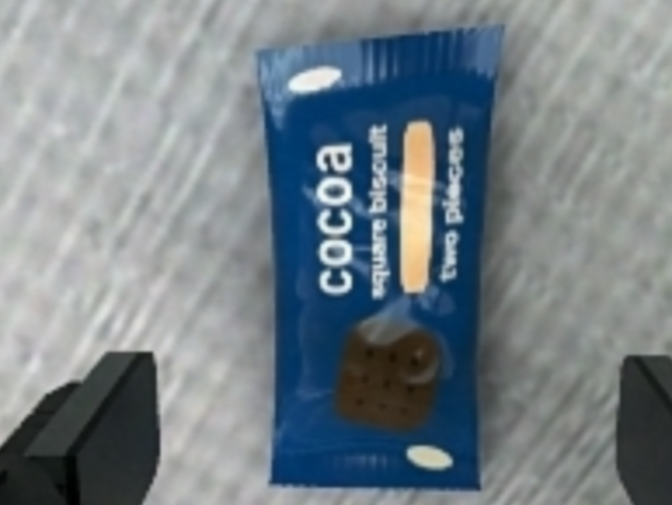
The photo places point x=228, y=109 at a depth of 21.8 cm.
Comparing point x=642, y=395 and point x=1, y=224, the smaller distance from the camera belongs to point x=642, y=395.
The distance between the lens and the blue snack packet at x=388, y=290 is 21.1 cm.
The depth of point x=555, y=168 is 21.8 cm.
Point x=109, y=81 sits 21.8 cm from the camera.
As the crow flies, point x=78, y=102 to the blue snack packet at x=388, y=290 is 8.7 cm.
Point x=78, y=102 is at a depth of 22.0 cm.
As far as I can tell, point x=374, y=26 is 21.1 cm from the camera.
